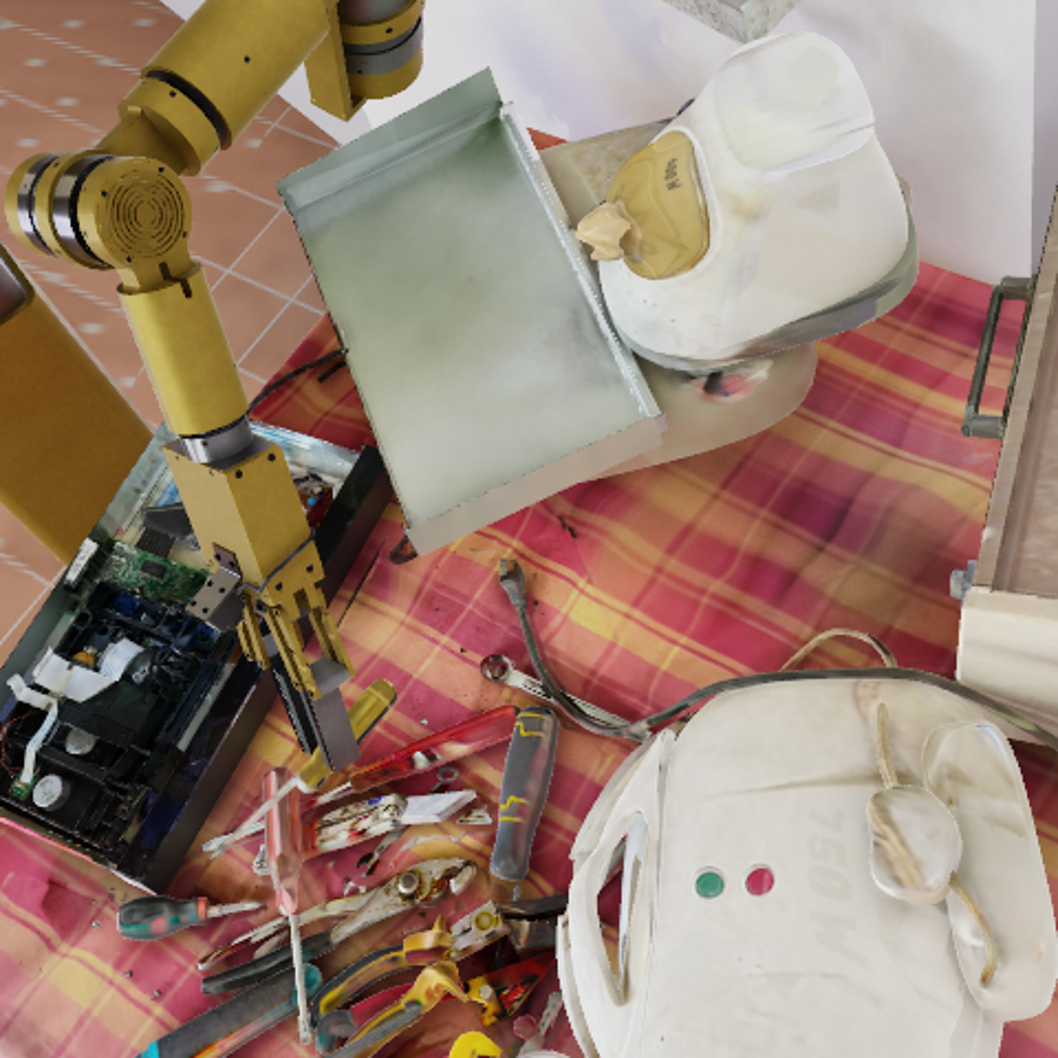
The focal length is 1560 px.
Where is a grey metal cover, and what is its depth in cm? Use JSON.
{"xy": [457, 234], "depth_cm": 123.0}
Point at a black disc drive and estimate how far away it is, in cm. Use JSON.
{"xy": [131, 721], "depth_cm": 115.0}
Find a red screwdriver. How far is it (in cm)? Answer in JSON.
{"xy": [430, 754], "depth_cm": 111.2}
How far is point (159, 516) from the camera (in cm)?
126.8
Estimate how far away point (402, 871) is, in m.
1.08
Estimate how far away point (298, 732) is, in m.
1.06
